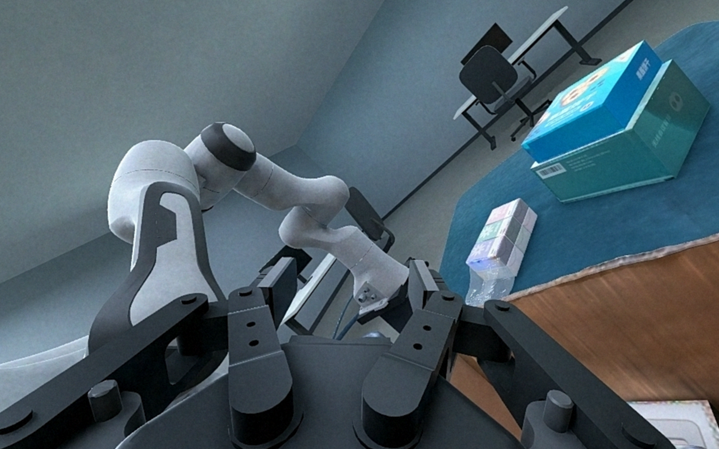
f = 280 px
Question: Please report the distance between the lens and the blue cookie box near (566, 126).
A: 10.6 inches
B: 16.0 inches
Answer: B

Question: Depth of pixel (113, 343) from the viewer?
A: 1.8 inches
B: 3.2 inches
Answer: B

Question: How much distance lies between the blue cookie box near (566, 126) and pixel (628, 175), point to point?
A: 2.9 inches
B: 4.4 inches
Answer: B

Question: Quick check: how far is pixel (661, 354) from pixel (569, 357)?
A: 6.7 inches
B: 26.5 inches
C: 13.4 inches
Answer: A

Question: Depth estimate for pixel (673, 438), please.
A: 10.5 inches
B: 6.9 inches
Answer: B

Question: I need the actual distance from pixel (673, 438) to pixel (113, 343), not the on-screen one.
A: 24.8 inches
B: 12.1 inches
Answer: B

